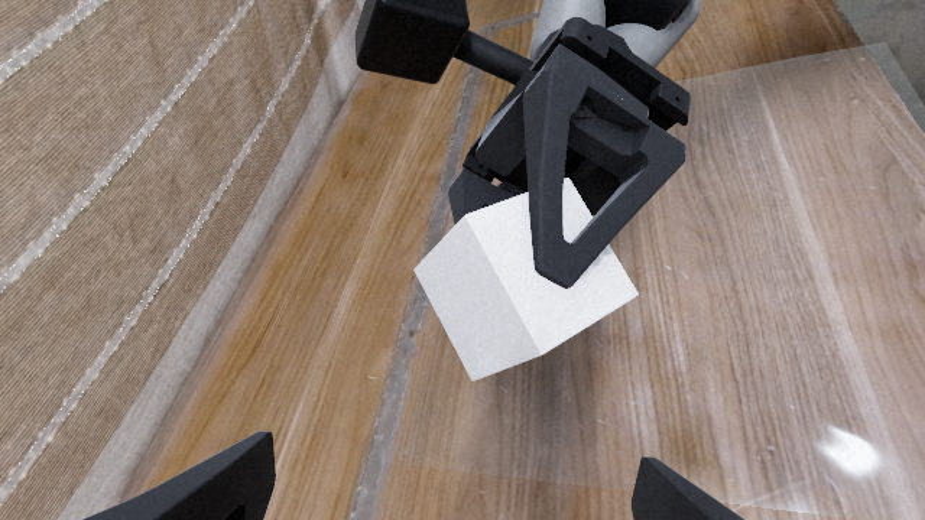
Q: distance from camera to the small white box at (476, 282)? Use m. Format: JSON
A: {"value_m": 0.177}
Q: Estimate the left/right move needed to align the gripper with the surface at (612, 97). Use m. Format: JSON Positive means right.
A: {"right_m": 0.056}
Q: Approach-axis distance from fingertips to the surface at (612, 97), please. Use m. Format: JSON
A: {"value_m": 0.111}
Q: Side offset from my fingertips to the small white box? Use m. Format: JSON Use signs: + is right.
A: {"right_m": 0.005}
Q: In the wrist image, what vertical offset does the small white box have from the end effector's pointing axis? Use m. Format: JSON Use signs: + is up.
A: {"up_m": 0.013}
Q: Sideways and up-down adjustment to point the claw at the surface at (597, 149)? Use m. Format: JSON Use signs: + is right and up.
A: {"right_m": 0.052, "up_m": 0.055}
Q: In this picture, how far from the camera is the surface at (357, 419)? Use m. Format: JSON
A: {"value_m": 0.452}
Q: How far must I push the gripper forward so the fingertips line up with the surface at (597, 149)? Use m. Format: JSON
A: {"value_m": 0.112}
